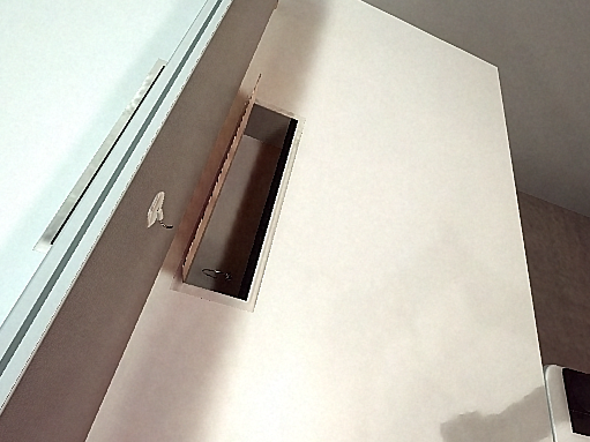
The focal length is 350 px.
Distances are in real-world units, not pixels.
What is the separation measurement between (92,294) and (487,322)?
26.24 inches

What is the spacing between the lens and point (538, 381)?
0.65 meters

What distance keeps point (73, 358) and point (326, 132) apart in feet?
1.93

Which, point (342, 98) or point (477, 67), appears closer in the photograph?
point (342, 98)

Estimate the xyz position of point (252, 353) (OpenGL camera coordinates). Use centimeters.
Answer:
(-5.8, -18.3, -51.6)

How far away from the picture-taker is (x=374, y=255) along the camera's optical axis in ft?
2.09

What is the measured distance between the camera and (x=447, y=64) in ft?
3.12

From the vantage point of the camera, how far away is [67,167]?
0.53 m

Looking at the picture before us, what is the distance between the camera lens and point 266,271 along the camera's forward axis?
56.5 centimetres

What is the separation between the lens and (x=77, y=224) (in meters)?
0.19

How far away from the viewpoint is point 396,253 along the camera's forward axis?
2.145 ft

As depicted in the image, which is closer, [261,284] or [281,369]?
[281,369]

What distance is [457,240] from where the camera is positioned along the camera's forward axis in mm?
712

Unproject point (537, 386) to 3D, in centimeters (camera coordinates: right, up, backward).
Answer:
(43.4, -29.0, -64.1)

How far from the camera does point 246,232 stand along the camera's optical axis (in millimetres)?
697

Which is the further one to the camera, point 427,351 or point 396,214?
point 396,214

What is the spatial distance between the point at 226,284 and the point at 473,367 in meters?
0.45

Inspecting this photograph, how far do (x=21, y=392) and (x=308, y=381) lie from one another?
0.41 metres

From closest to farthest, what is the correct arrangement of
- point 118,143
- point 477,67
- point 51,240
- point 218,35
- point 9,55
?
point 118,143
point 218,35
point 51,240
point 9,55
point 477,67

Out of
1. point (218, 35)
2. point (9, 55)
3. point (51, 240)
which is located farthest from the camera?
point (9, 55)

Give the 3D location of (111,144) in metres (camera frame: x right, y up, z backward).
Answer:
(-0.292, 0.124, -0.562)

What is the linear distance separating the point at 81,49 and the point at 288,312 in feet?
1.90

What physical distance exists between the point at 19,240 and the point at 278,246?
0.35 metres
